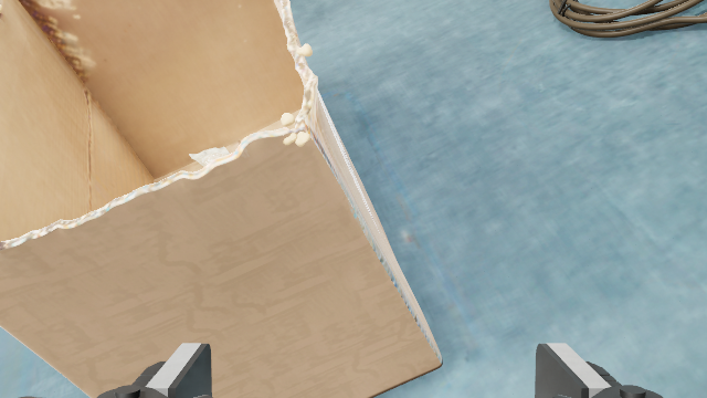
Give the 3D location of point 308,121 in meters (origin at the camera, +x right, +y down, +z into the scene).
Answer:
(-0.014, -0.024, 0.216)

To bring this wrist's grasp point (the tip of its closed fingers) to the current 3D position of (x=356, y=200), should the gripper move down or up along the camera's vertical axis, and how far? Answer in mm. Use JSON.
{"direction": "up", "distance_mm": 47}

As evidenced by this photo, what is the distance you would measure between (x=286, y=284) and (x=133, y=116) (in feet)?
0.792

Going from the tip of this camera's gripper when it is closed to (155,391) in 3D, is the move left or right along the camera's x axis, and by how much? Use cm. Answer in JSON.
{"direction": "left", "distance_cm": 4.6}

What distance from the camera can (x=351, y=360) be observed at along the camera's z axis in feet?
0.965

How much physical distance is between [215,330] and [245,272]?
0.032 meters

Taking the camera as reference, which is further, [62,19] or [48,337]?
[62,19]

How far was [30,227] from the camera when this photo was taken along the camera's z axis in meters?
0.285

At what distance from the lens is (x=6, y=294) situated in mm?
228

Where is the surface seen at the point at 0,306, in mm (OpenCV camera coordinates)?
(-115, 35, 231)

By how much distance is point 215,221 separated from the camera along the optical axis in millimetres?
221

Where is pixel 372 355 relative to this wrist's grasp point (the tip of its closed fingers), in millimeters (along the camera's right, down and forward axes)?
(3, 18, 102)

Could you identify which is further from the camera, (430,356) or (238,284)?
(430,356)

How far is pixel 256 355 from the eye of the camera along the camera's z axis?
277 millimetres

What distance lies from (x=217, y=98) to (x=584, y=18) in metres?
0.232

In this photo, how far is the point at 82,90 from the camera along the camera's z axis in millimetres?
423

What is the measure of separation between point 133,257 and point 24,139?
0.432ft

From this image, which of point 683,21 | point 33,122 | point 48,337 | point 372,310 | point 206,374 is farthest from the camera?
point 683,21

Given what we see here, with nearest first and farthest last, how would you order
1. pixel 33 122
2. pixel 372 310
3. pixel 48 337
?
pixel 48 337 → pixel 372 310 → pixel 33 122

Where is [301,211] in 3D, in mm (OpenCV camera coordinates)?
(-17, 4, 231)

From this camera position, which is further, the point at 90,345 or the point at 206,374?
the point at 90,345

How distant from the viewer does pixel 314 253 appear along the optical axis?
0.246 meters

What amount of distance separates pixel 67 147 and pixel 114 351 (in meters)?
0.146

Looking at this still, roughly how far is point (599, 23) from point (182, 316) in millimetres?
302

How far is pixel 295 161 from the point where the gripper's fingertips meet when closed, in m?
0.067

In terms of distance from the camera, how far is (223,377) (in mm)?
281

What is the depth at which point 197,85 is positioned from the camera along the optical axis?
17.65 inches
